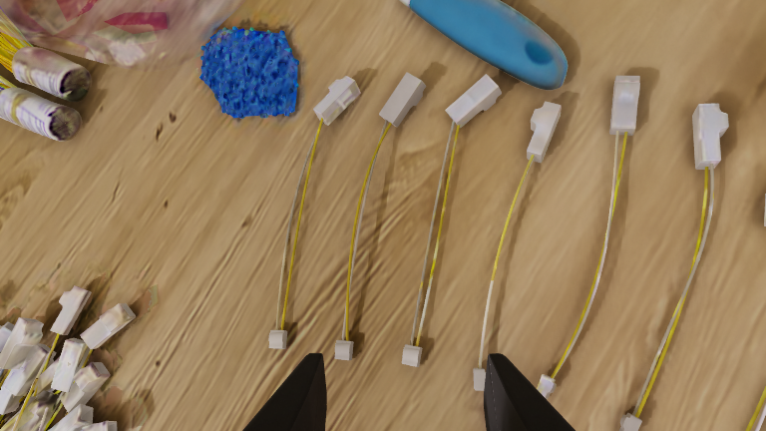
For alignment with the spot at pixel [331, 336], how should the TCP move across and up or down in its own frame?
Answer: Left 0.031 m, down 0.088 m.
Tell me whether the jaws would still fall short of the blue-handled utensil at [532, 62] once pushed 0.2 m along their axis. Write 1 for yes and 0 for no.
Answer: 0
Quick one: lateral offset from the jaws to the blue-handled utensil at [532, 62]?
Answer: Right 0.063 m.
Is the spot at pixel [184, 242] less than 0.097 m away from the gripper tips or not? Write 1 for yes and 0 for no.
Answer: 0
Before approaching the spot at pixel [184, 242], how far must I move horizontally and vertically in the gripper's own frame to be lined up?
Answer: Left 0.118 m, down 0.070 m.
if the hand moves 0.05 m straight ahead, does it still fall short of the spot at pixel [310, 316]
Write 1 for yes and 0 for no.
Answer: 1
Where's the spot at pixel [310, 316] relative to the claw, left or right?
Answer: Left.
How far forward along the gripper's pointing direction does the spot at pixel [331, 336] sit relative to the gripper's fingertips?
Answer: 0.109 m.
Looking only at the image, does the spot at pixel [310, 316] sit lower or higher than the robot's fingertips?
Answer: Higher.
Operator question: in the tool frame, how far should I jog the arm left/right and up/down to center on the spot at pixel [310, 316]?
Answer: Left 0.042 m, down 0.083 m.
